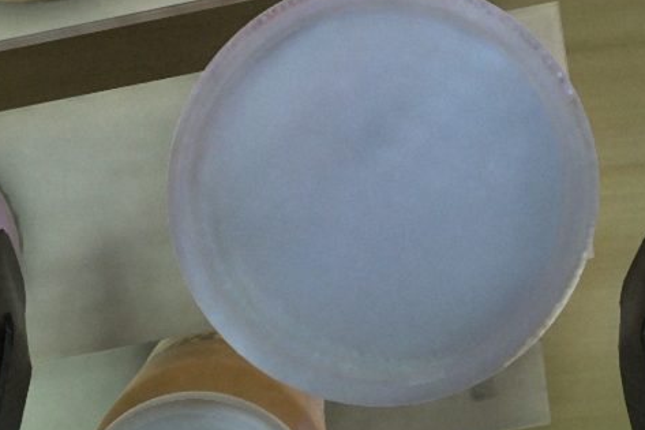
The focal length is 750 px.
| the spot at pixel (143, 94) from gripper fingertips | 10 cm. |
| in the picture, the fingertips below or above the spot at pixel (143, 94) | Below. |
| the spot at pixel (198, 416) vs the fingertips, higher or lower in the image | Lower. |
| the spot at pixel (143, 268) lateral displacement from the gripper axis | 4 cm to the left. |
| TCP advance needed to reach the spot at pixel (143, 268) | 6 cm. |
